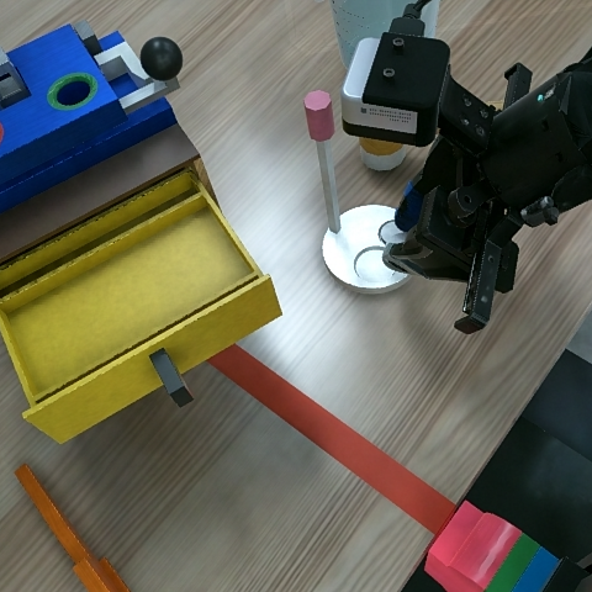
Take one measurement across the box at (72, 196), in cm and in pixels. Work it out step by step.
Physical size ≈ 20.2 cm
Opposite edges: (14, 49), (150, 391)
Size in the image = √((150 − 14)² + (391 − 49)²) = 368 px
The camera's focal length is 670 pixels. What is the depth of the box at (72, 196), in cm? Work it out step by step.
Depth = focal length × physical size ÷ size in the image = 670 × 20.2 ÷ 368 = 36.8 cm
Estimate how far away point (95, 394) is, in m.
0.318
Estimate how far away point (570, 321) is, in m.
0.412
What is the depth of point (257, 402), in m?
0.410
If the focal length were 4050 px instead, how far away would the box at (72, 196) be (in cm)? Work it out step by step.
Depth = focal length × physical size ÷ size in the image = 4050 × 20.2 ÷ 368 = 222.3 cm
